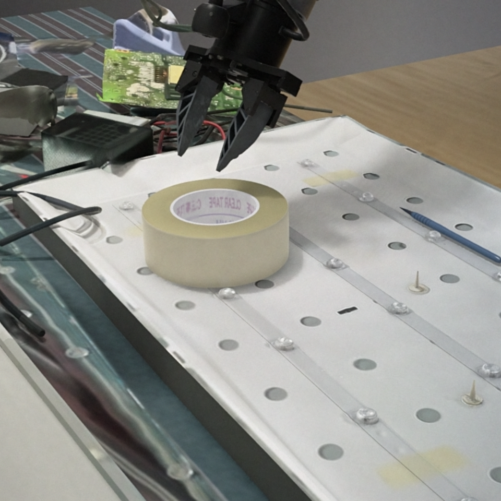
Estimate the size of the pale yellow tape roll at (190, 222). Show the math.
True span ≈ 13.0 cm
Opposite edges: (142, 235), (289, 230)
Span in pixels = sqrt((289 - 142)^2 + (235 - 230)^2) = 147 px
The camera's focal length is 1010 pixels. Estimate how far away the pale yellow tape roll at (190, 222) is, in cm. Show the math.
Depth = focal length * true span / span in pixels = 1010 * 13.0 / 147 = 89.3 cm
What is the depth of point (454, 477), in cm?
64.0
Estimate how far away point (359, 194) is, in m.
1.047
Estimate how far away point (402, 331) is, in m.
0.803
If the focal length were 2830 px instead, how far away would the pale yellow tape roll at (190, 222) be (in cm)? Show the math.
Depth = focal length * true span / span in pixels = 2830 * 13.0 / 147 = 250.3 cm
